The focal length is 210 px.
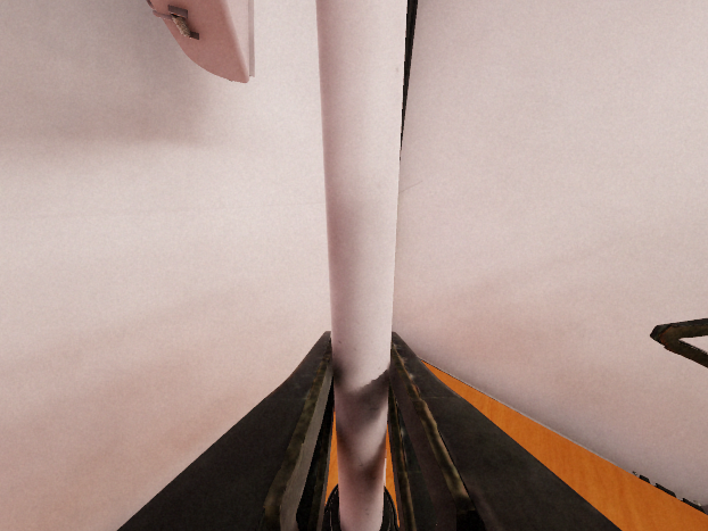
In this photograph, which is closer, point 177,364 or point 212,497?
point 212,497

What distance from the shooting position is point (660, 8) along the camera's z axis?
0.953ft

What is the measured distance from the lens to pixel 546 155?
399mm

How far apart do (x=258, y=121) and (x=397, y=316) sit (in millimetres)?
642

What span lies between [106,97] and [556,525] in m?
0.382

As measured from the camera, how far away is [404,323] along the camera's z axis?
28.41 inches

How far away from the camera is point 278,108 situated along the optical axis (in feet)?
1.100

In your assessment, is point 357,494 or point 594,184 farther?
point 594,184

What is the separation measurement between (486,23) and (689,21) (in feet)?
0.886

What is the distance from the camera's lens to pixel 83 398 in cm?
25.9

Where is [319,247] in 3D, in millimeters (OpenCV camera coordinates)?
(-77, -43, 484)

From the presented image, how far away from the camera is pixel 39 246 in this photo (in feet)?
0.676

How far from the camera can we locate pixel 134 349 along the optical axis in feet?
0.929

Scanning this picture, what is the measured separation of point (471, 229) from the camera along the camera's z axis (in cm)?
51.5

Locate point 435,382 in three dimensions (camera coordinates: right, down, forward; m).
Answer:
(0.021, 0.030, 0.056)

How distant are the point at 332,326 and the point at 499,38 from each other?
24.86 inches

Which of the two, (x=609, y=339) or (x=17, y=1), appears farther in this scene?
(x=609, y=339)
